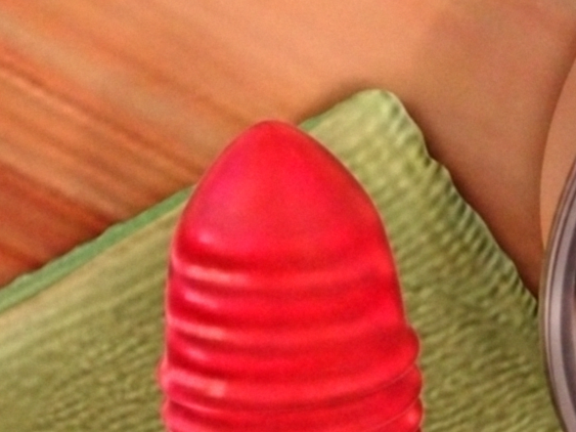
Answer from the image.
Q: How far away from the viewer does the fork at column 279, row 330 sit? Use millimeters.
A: About 71 millimeters
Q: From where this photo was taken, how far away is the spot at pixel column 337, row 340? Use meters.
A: About 0.071 meters
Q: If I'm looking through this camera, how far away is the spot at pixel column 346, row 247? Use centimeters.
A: About 7.0 centimeters
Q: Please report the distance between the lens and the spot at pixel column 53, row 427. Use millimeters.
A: About 124 millimeters
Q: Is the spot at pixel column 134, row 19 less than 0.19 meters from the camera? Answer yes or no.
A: Yes
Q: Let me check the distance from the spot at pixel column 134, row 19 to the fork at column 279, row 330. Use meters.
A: About 0.048 meters
